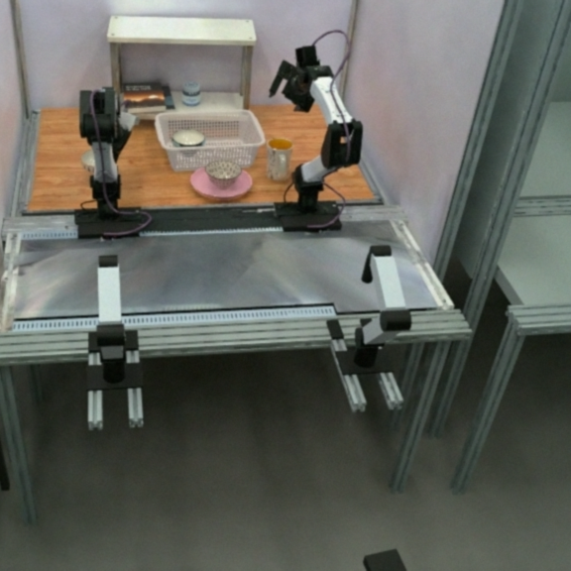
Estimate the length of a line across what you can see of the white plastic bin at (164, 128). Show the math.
Actual size: about 34.7 cm
Edges: (160, 142), (264, 136)
Size in the image = sqrt((264 - 160)^2 + (142 - 136)^2) = 104 px
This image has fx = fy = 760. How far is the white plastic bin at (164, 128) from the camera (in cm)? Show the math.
Depth = focal length * actual size / size in the image = 760 * 34.7 / 104 = 253.6 cm
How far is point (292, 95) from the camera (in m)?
2.29
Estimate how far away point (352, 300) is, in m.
2.06
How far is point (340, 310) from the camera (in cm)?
202.4
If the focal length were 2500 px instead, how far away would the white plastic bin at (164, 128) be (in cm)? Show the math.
Depth = focal length * actual size / size in the image = 2500 * 34.7 / 104 = 834.1 cm
